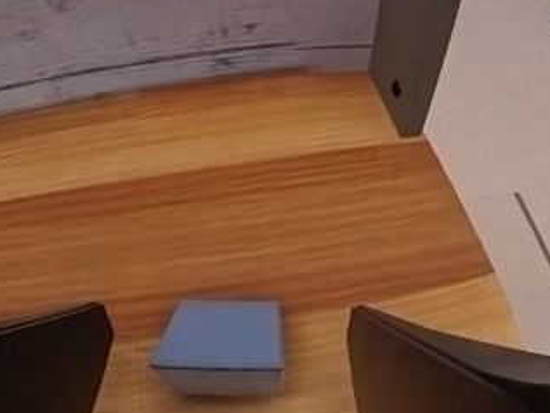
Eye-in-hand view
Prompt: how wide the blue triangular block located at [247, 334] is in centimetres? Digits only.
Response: 2.9

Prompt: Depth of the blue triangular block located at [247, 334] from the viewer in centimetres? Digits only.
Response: 11.4

